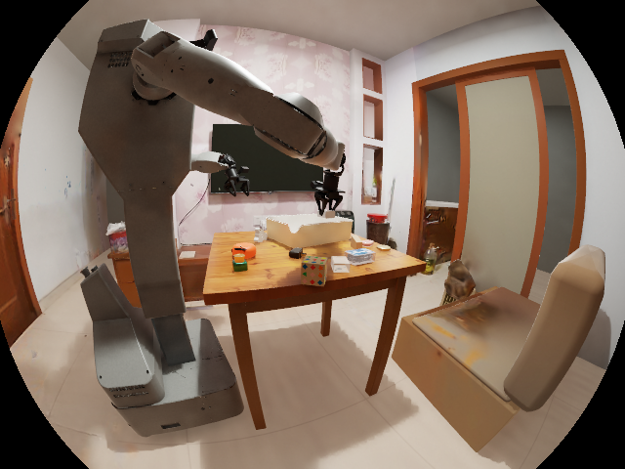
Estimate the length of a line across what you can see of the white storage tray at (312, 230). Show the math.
Real size ≈ 36.1 cm
Edges: (267, 233), (351, 227)
Apparent size = √((351 − 267)² + (233 − 227)²) = 84 px
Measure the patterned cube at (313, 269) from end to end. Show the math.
Real size ≈ 7.1 cm
Edges: (313, 285), (314, 256)
Apparent size = √((314 − 313)² + (285 − 256)²) = 29 px
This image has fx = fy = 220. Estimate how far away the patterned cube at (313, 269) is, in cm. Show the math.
Distance = focal length × real size / apparent size = 220 × 7.1 / 29 = 53.9 cm
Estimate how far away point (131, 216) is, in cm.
49.0
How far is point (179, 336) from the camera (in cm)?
65.4
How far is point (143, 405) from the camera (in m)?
0.42
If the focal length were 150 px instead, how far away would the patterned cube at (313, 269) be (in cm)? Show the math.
Distance = focal length × real size / apparent size = 150 × 7.1 / 29 = 36.7 cm
